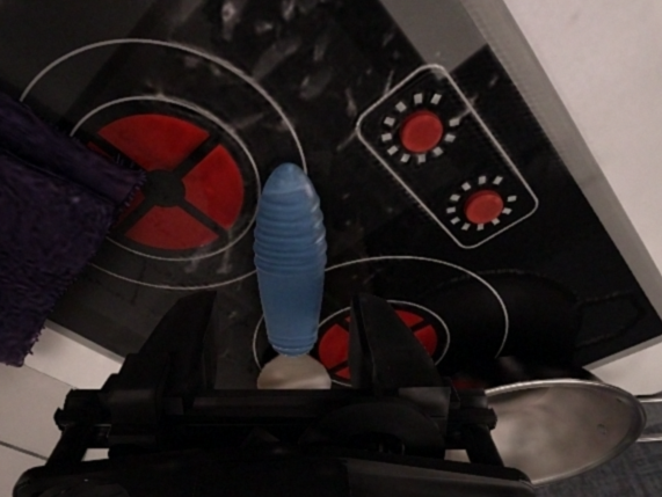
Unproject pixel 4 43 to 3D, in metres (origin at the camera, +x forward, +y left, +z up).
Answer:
(0.119, 0.083, 0.052)

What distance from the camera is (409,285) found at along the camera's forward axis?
188 mm

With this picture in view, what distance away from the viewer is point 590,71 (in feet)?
0.465

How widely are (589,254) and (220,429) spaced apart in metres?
0.144

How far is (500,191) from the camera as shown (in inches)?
6.37

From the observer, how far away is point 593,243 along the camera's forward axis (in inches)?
7.08

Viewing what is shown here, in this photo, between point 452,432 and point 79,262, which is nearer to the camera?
point 452,432

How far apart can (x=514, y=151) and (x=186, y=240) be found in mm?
109

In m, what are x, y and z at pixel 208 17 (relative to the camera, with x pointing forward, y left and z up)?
(0.120, 0.031, 0.057)

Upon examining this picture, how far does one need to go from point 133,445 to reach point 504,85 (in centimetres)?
13.0

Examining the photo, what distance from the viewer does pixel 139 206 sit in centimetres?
15.5

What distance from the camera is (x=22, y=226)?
0.139 m

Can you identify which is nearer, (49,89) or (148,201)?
(49,89)

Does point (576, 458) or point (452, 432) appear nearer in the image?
point (452, 432)

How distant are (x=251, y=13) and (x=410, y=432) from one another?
0.342 ft

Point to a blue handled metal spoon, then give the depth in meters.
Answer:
(293, 258), 0.152 meters

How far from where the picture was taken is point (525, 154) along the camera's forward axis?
0.153 metres

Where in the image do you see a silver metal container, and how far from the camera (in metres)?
(568, 438), 0.243 metres

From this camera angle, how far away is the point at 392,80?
0.134m
